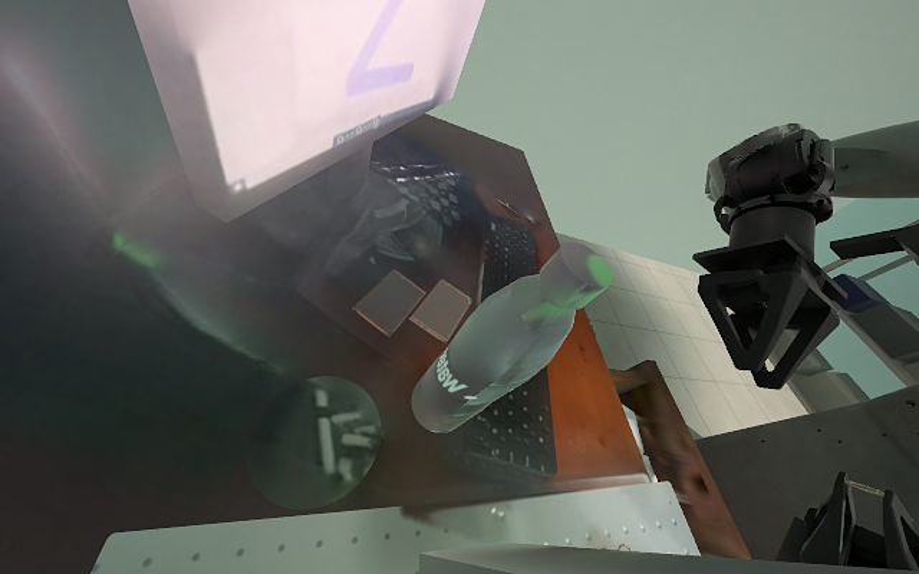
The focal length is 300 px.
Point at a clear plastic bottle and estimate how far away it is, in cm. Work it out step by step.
Pixel: (480, 368)
Opposite edges: (459, 331), (519, 384)
Size in the image = √((519 − 459)² + (384 − 331)²) = 80 px
Real size ≈ 5.6 cm
Distance = focal length × real size ÷ size in the image = 300 × 5.6 ÷ 80 = 21.0 cm
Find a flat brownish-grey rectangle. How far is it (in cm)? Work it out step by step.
Pixel: (444, 299)
Opposite edges: (425, 299), (459, 321)
Size in the image = √((459 − 425)² + (321 − 299)²) = 40 px
Real size ≈ 5.8 cm
Distance = focal length × real size ÷ size in the image = 300 × 5.8 ÷ 40 = 43.5 cm
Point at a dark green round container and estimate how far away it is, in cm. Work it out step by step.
Pixel: (329, 413)
Opposite edges: (270, 400), (356, 485)
Size in the image = √((356 − 270)² + (485 − 400)²) = 121 px
Real size ≈ 10.3 cm
Distance = focal length × real size ÷ size in the image = 300 × 10.3 ÷ 121 = 25.5 cm
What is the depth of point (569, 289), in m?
0.154
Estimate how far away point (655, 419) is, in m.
0.516
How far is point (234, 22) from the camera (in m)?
0.160
